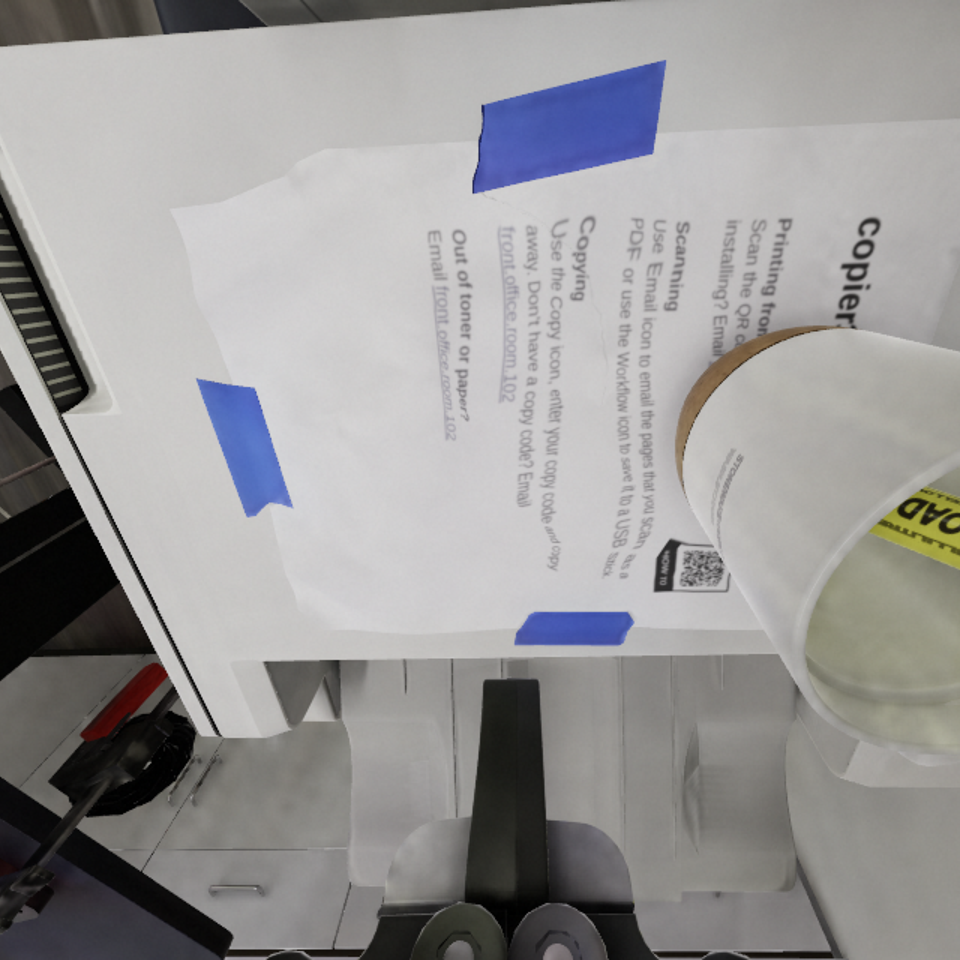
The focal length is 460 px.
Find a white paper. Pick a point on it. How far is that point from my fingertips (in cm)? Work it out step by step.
Where the fingertips would meet: at (512, 715), depth ≈ 10.0 cm
White paper: at (489, 494), depth ≈ 21.4 cm
Forward = object depth - fingertip depth = 21.4 - 10.0 = 11.4 cm
Right of the fingertips ≈ -1.2 cm
Down from the fingertips ≈ -4.4 cm
Straight-line distance = √(forward² + right² + down²) = √(11.4² + (-1.2)² + (-4.4)²) = 12.3 cm
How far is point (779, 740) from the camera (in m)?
0.358
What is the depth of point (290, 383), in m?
0.193
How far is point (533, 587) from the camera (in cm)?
23.7
